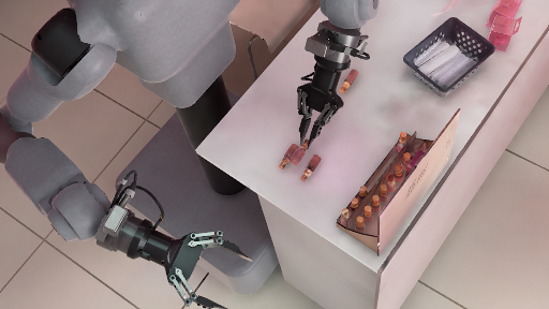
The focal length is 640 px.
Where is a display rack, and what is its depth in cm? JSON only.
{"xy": [388, 215], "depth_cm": 108.7}
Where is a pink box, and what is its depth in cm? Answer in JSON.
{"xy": [498, 34], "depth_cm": 134.8}
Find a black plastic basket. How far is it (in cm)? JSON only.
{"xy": [450, 34], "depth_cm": 139.4}
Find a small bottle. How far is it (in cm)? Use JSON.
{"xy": [296, 161], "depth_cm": 127.0}
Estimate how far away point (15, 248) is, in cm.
215.5
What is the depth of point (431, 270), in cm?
196.4
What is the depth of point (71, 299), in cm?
205.0
